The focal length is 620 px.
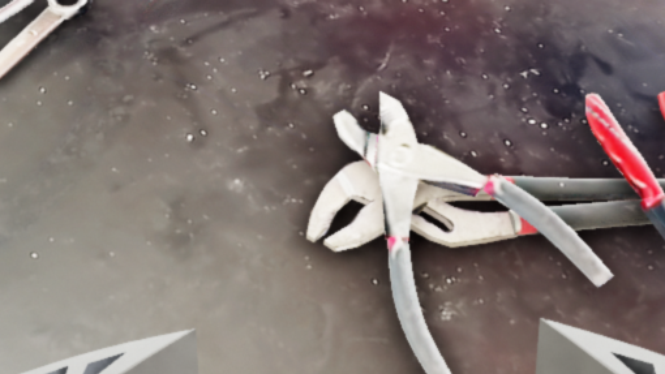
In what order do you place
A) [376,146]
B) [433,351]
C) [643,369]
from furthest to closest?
1. [376,146]
2. [433,351]
3. [643,369]

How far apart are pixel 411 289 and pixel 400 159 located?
0.236ft

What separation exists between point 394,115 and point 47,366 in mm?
266

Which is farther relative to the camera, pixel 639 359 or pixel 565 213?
pixel 565 213

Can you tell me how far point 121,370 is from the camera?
0.097 meters

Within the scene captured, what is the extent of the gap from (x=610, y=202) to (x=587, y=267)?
5.2 centimetres

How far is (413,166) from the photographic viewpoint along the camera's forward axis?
32.8 cm

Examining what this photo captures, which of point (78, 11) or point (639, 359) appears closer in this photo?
point (639, 359)

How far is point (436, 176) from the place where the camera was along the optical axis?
32.5cm

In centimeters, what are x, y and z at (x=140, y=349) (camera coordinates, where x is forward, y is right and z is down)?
(10.9, -3.4, 2.9)

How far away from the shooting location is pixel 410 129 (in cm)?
33.8

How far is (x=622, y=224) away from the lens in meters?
0.329

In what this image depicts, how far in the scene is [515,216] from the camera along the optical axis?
322 millimetres

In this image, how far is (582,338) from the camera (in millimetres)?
108

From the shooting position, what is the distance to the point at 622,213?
12.89 inches

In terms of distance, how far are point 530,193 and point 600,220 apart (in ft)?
0.126

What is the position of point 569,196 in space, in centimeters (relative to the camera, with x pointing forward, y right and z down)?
(33.5, 12.8, 0.5)
